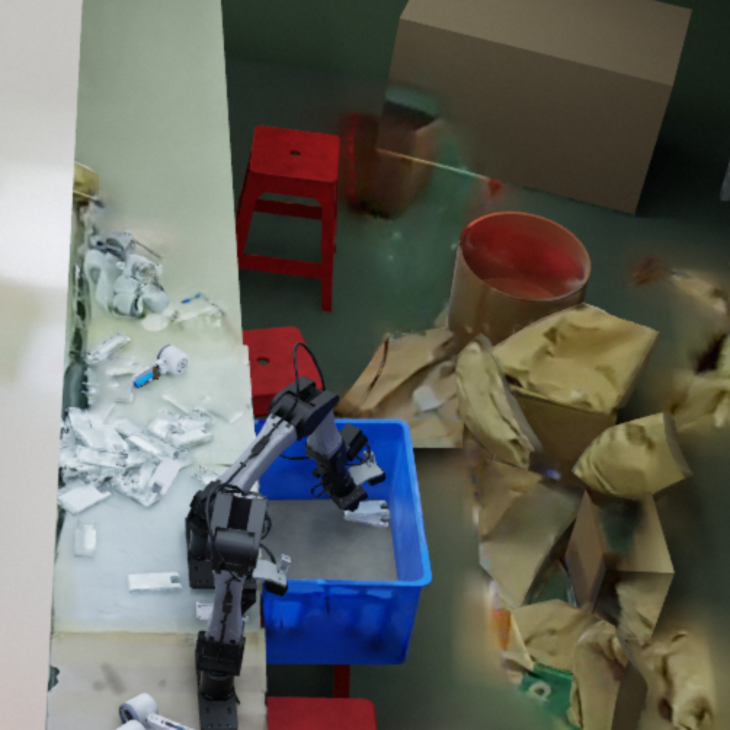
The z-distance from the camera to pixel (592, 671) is 4.60 meters.
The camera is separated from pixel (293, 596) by 3.97 meters.
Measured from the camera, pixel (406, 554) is 4.23 meters away.
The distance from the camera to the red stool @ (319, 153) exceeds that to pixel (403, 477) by 1.38 meters.
